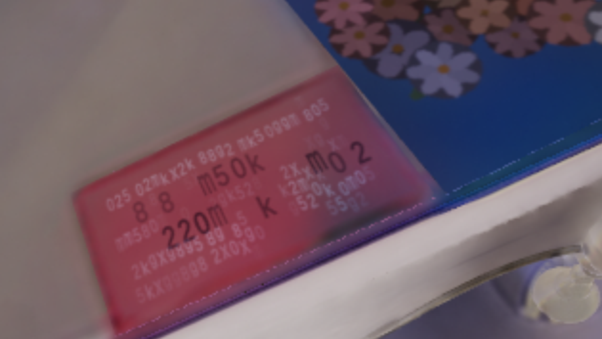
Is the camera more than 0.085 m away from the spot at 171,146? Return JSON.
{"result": true}

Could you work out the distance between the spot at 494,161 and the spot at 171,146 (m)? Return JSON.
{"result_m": 0.090}

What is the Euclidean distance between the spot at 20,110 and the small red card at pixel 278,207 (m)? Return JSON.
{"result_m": 0.096}

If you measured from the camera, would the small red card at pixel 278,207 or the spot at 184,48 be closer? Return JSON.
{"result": "small red card at pixel 278,207"}

